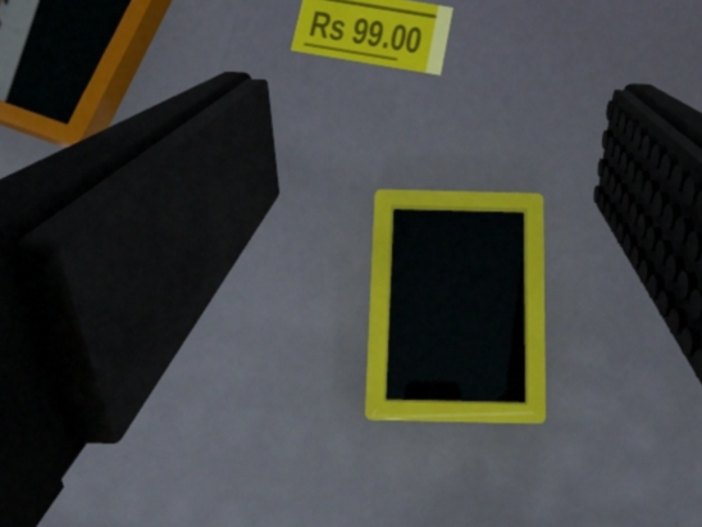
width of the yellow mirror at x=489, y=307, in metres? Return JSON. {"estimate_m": 0.040}
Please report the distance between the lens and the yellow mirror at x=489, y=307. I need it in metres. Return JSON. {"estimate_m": 0.141}
